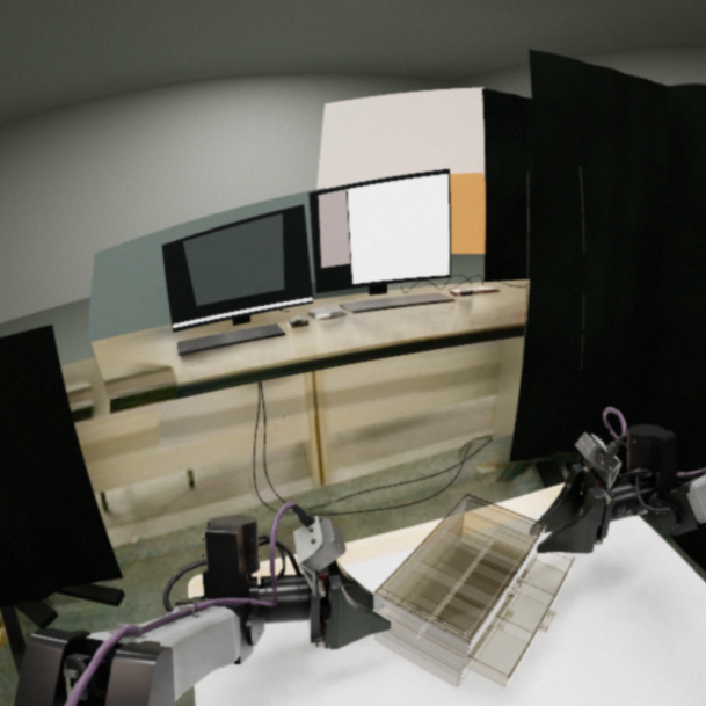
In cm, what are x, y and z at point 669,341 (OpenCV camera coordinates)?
(120.3, -9.9, 153.4)

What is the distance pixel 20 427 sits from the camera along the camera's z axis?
90.4cm

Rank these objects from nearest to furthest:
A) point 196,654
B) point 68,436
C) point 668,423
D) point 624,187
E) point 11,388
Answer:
point 196,654 → point 11,388 → point 68,436 → point 624,187 → point 668,423

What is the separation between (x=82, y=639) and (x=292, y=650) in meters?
0.399

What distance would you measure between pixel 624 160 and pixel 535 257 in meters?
0.529

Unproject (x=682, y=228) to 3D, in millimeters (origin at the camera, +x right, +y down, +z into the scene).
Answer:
(1179, -505, 1398)

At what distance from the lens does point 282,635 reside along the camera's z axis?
0.552 metres

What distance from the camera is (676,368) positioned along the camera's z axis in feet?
4.961

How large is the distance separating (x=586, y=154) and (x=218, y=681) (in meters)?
1.725

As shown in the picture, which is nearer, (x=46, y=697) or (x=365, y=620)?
(x=46, y=697)

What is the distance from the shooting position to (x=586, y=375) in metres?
1.688

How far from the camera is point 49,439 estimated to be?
938mm

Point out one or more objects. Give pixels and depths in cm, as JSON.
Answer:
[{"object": "smoky clear drawer box", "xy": [493, 588], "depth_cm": 49.8}]

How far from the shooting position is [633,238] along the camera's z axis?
59.60 inches

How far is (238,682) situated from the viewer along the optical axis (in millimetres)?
479

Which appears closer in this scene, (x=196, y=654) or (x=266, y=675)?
(x=196, y=654)

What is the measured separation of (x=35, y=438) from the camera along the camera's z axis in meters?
0.925

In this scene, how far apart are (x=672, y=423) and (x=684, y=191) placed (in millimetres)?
877
